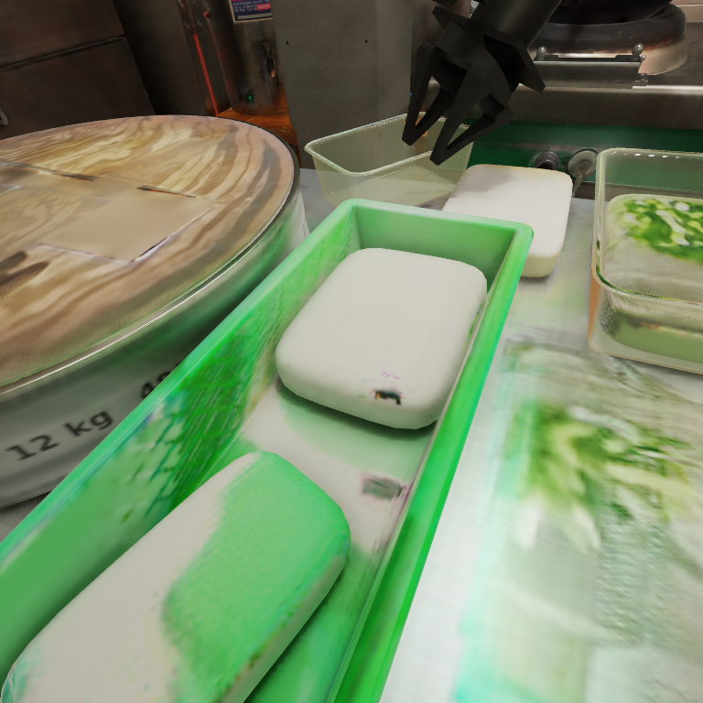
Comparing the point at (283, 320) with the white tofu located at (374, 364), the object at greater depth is the point at (283, 320).
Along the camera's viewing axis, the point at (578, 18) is 35.6 inches out.
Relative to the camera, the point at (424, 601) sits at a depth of 7.4 inches.
